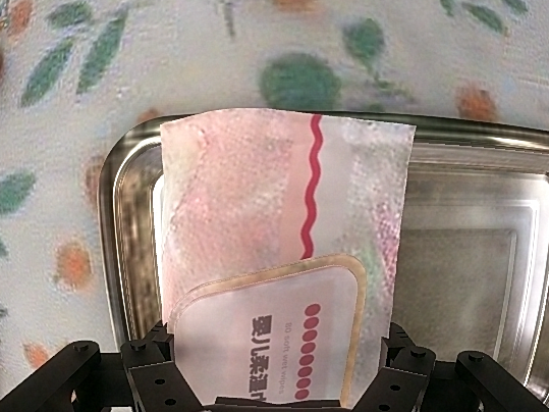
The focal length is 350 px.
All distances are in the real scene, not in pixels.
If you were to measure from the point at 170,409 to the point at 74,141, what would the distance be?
14.0 centimetres

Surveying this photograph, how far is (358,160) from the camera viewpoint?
11.7cm

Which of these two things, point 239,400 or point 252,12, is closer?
point 239,400

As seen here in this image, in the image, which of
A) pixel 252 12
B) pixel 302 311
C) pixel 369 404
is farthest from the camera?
pixel 252 12

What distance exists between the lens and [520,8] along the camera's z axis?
145 millimetres

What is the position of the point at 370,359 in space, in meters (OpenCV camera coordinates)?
(0.034, 0.054, 0.115)

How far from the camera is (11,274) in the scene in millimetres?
161

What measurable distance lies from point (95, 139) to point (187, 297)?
0.311 feet

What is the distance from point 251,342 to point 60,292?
4.69 inches

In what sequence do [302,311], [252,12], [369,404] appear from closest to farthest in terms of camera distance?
[369,404] < [302,311] < [252,12]

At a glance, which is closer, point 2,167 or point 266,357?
point 266,357

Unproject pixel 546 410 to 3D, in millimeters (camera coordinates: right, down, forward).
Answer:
(67, 49, 58)

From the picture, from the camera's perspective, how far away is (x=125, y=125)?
15.3 cm

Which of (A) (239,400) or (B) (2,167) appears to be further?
(B) (2,167)

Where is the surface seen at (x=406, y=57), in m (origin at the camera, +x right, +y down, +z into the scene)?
(0.062, -0.071, 0.150)

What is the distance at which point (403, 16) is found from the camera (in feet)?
0.485

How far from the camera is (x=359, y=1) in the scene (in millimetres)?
147

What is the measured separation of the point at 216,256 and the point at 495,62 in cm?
16.6

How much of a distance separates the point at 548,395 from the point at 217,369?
0.658 feet

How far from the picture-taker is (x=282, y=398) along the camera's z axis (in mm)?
111

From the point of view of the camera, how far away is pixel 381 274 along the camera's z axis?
11.3 cm

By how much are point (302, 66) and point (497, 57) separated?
105mm

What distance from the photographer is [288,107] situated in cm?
15.2
